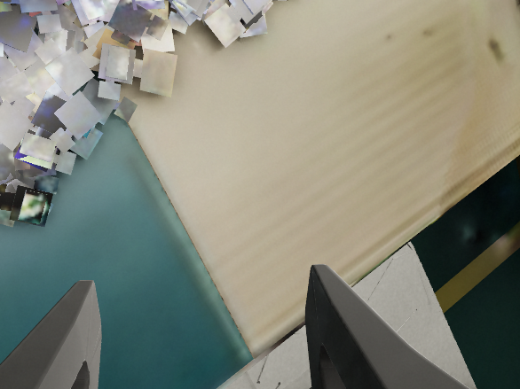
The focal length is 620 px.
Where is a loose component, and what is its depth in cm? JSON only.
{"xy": [114, 68], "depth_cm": 21.4}
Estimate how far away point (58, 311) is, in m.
0.101
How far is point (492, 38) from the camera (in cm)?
28.9
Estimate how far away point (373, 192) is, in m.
0.269
